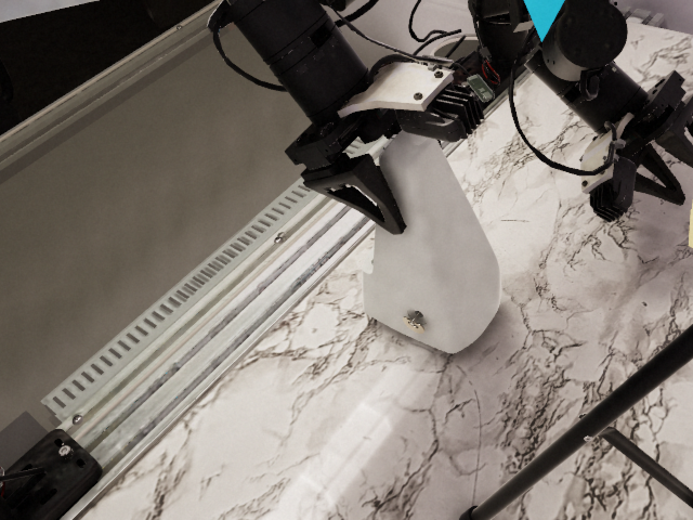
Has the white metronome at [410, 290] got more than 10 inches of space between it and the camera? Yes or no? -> yes
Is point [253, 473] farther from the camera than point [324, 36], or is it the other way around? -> point [253, 473]
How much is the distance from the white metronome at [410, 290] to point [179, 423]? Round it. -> approximately 9 inches
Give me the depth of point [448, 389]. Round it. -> approximately 25 inches
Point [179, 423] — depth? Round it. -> approximately 26 inches
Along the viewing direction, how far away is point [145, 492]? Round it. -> approximately 24 inches
